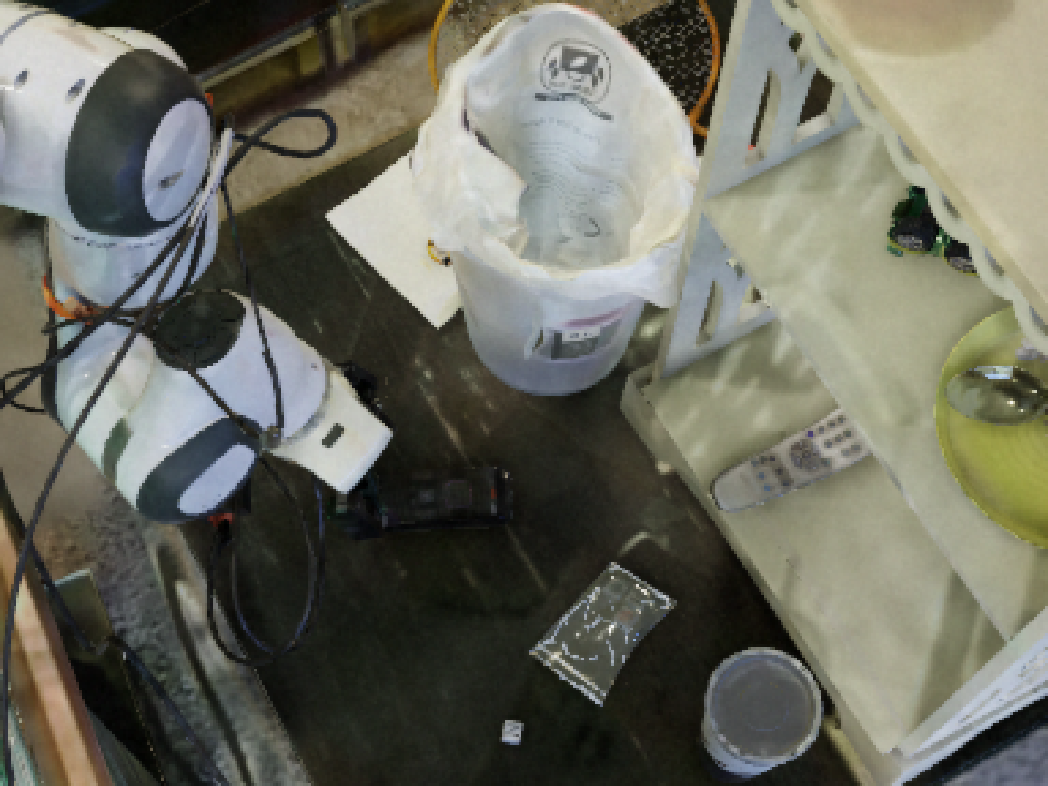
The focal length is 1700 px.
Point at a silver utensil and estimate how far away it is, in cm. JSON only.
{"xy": [1030, 402], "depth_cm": 114.0}
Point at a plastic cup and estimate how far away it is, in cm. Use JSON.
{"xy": [768, 691], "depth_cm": 132.8}
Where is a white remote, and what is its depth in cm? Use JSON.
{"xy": [825, 454], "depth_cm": 144.9}
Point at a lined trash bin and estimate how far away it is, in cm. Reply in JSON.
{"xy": [517, 165], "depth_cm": 150.9}
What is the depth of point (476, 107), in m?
1.397
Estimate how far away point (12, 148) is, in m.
0.902
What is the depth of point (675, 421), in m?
1.501
